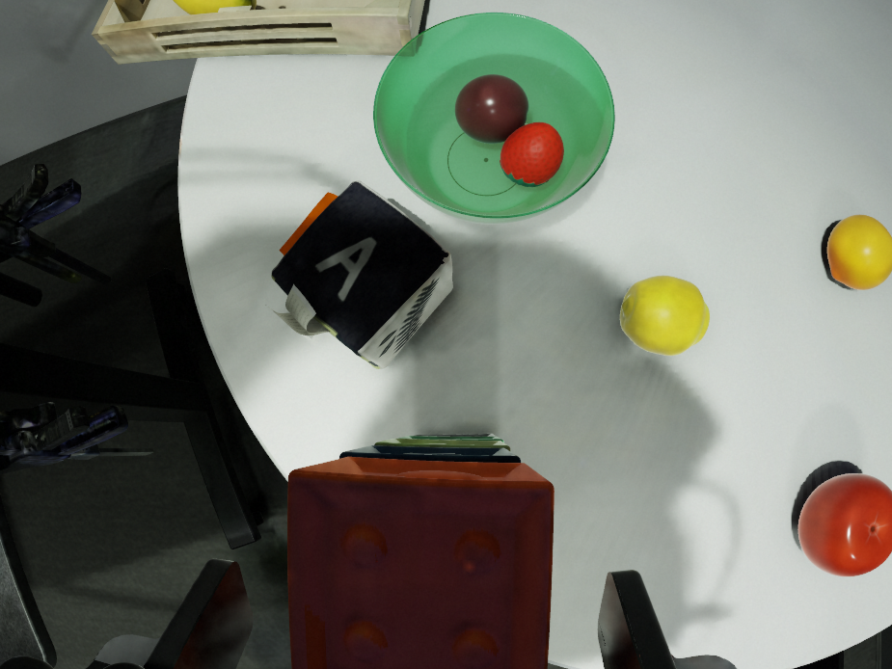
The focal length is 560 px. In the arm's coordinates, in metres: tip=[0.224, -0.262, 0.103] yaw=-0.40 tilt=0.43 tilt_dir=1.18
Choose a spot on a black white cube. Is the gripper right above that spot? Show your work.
Black white cube: pixel (344, 275)
Going straight down, the gripper lands at: (432, 547)
Gap right in the image ≈ -0.061 m
Gap up in the image ≈ 0.118 m
Image right, in the arm's axes = (cos(yaw), sin(yaw)) = (cos(-0.40), sin(-0.40)) = (0.921, -0.389)
Image up, in the arm's axes = (-sin(yaw), cos(yaw)) = (0.389, 0.921)
Move = gap right × image right + gap up × image up = -0.061 × (0.921, -0.389) + 0.118 × (0.389, 0.921) = (-0.010, 0.132) m
Goal = tip + move = (0.224, -0.262) + (-0.010, 0.132) = (0.214, -0.130) m
Distance to move = √((-0.010)² + 0.132²) = 0.132 m
Lined up (within 0.02 m)? 0.132 ≥ 0.02, so no
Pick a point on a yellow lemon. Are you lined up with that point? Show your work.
Yellow lemon: pixel (657, 322)
Going straight down, the gripper lands at: (432, 547)
Gap right in the image ≈ 0.127 m
Gap up in the image ≈ 0.096 m
Image right, in the arm's axes = (cos(yaw), sin(yaw)) = (cos(-0.40), sin(-0.40)) = (0.921, -0.389)
Image up, in the arm's axes = (-sin(yaw), cos(yaw)) = (0.389, 0.921)
Move = gap right × image right + gap up × image up = 0.127 × (0.921, -0.389) + 0.096 × (0.389, 0.921) = (0.154, 0.039) m
Goal = tip + move = (0.224, -0.262) + (0.154, 0.039) = (0.378, -0.223) m
Distance to move = √(0.154² + 0.039²) = 0.159 m
Lined up (within 0.02 m)? 0.159 ≥ 0.02, so no
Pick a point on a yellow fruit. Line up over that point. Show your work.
Yellow fruit: pixel (860, 247)
Going straight down, the gripper lands at: (432, 547)
Gap right in the image ≈ 0.302 m
Gap up in the image ≈ 0.151 m
Image right, in the arm's axes = (cos(yaw), sin(yaw)) = (cos(-0.40), sin(-0.40)) = (0.921, -0.389)
Image up, in the arm's axes = (-sin(yaw), cos(yaw)) = (0.389, 0.921)
Move = gap right × image right + gap up × image up = 0.302 × (0.921, -0.389) + 0.151 × (0.389, 0.921) = (0.337, 0.022) m
Goal = tip + move = (0.224, -0.262) + (0.337, 0.022) = (0.561, -0.240) m
Distance to move = √(0.337² + 0.022²) = 0.338 m
Lined up to begin with (within 0.02 m)? 0.338 ≥ 0.02, so no
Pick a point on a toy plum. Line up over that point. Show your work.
Toy plum: pixel (478, 111)
Going straight down, the gripper lands at: (432, 547)
Gap right in the image ≈ 0.016 m
Gap up in the image ≈ 0.241 m
Image right, in the arm's axes = (cos(yaw), sin(yaw)) = (cos(-0.40), sin(-0.40)) = (0.921, -0.389)
Image up, in the arm's axes = (-sin(yaw), cos(yaw)) = (0.389, 0.921)
Move = gap right × image right + gap up × image up = 0.016 × (0.921, -0.389) + 0.241 × (0.389, 0.921) = (0.108, 0.216) m
Goal = tip + move = (0.224, -0.262) + (0.108, 0.216) = (0.332, -0.046) m
Distance to move = √(0.108² + 0.216²) = 0.241 m
Lined up to begin with (within 0.02 m)? 0.241 ≥ 0.02, so no
